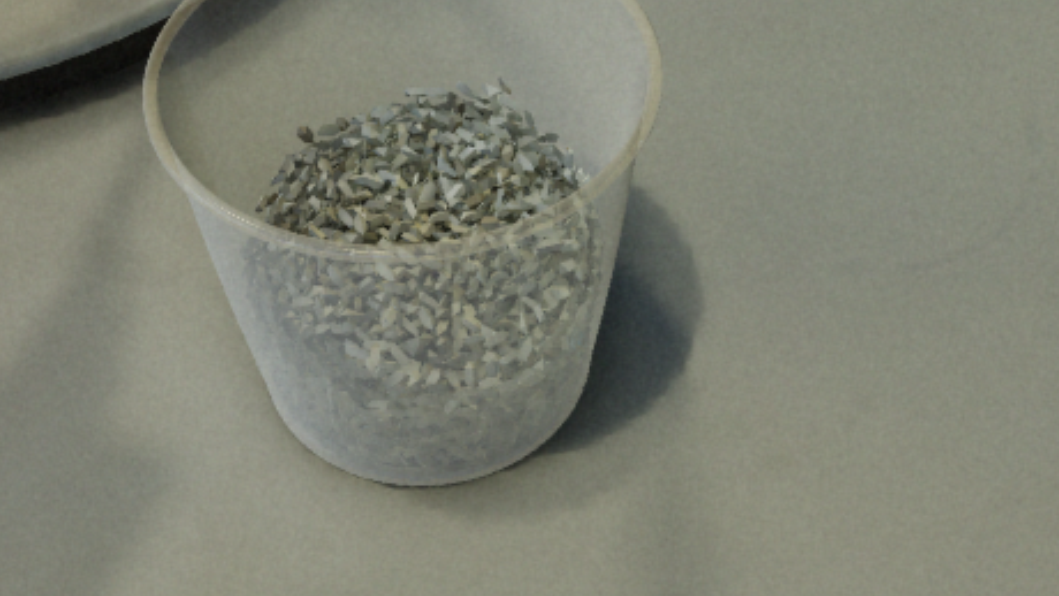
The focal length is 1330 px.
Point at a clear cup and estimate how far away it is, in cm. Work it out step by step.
Pixel: (436, 406)
Opposite edges: (221, 282), (662, 74)
Apparent span = √((662 - 221)² + (282 - 74)²) = 488 px
Physical span ≈ 6.5 cm
Distance from the camera = focal length × physical span / apparent span = 1330 × 6.5 / 488 = 17.7 cm
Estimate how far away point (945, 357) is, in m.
0.224
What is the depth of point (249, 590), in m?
0.197
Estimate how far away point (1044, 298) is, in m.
0.232
